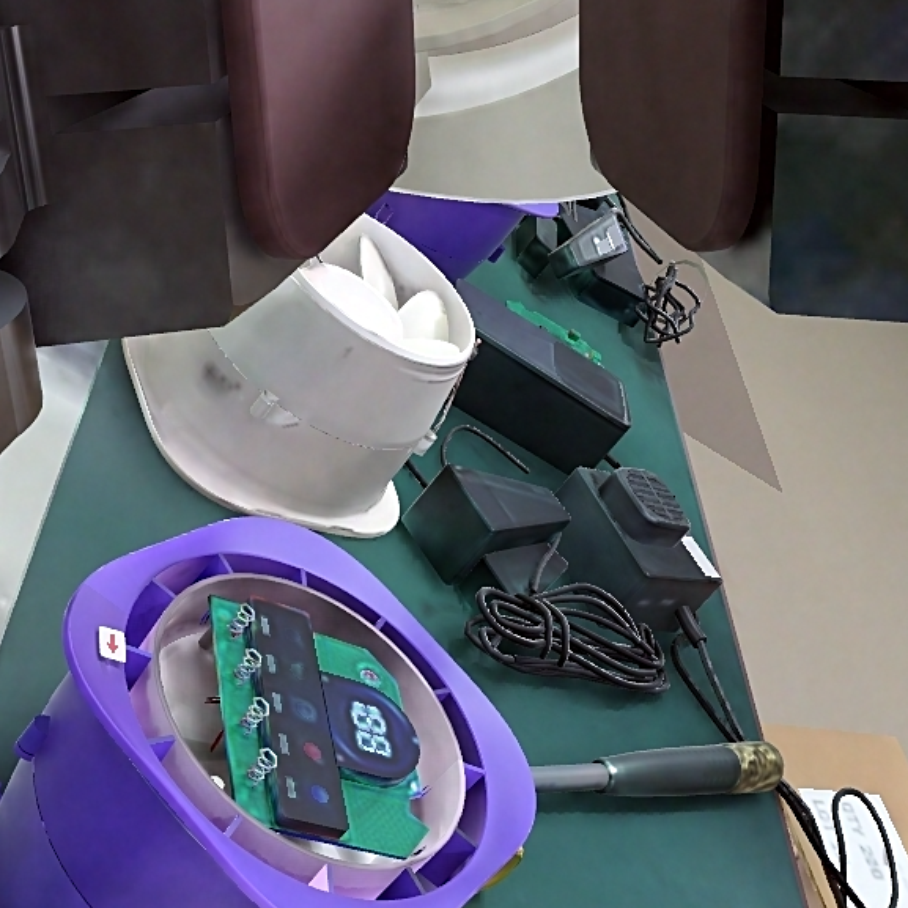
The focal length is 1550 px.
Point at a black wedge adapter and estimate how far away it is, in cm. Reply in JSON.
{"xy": [476, 531], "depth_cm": 74.0}
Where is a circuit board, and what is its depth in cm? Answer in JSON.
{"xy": [285, 741], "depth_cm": 43.9}
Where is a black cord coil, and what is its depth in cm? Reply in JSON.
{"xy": [606, 647], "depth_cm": 76.7}
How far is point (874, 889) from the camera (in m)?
1.41
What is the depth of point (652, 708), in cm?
78.2
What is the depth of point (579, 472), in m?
0.84
